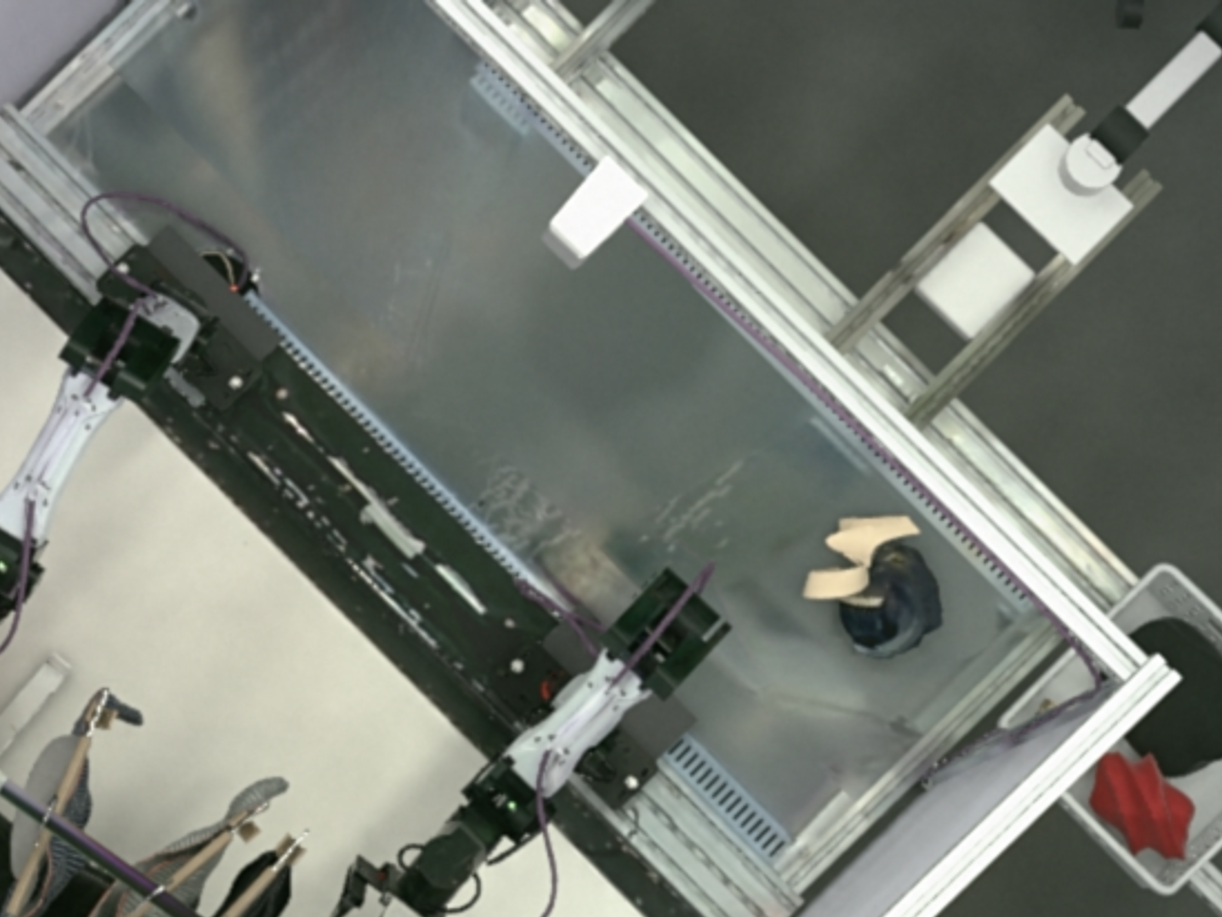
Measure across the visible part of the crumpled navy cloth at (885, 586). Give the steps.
Physical size ~ 14.9 cm
Edge pixels: (833, 534), (931, 631)
Size in pixels = sqrt((931 - 833)**2 + (631 - 534)**2) = 138 px
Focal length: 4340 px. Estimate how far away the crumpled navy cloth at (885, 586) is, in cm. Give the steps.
Depth = focal length * physical size / size in pixels = 4340 * 14.9 / 138 = 468.6 cm
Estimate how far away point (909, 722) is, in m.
4.71
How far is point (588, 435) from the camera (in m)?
4.75
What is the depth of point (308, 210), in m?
4.77
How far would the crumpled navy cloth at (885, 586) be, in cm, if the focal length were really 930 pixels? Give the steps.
Depth = focal length * physical size / size in pixels = 930 * 14.9 / 138 = 100.4 cm
